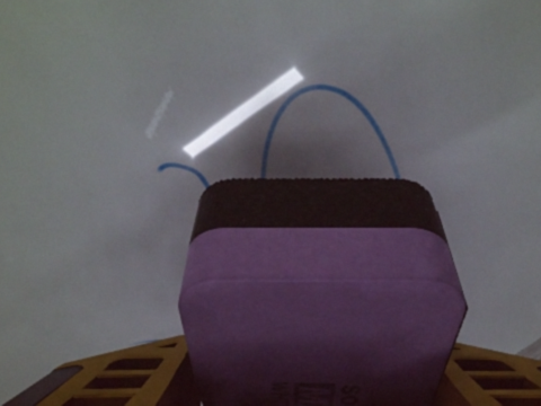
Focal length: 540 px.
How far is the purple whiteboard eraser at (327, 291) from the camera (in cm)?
8.8
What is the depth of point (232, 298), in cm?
9.0
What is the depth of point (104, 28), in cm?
13.1
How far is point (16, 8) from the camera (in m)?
0.127
